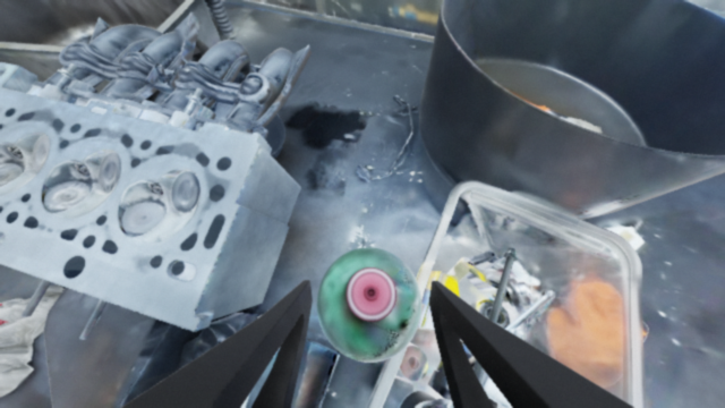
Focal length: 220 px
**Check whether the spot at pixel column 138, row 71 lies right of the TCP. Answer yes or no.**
No

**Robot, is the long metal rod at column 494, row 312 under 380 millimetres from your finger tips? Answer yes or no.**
Yes

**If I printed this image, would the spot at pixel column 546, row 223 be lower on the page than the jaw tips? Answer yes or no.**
No.

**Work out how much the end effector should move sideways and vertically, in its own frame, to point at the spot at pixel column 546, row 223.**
Go 208 millimetres right and 38 millimetres down.

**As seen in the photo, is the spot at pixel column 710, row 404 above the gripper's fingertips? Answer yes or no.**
No.

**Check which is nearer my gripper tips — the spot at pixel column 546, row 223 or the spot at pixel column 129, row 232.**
The spot at pixel column 129, row 232 is the closer one.

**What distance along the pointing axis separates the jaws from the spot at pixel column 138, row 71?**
Something like 224 millimetres.

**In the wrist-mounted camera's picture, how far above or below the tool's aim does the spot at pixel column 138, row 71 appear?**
Estimate: 127 millimetres up.

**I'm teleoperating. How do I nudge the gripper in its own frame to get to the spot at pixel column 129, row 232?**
Move 203 millimetres left, 13 millimetres down and 76 millimetres forward.

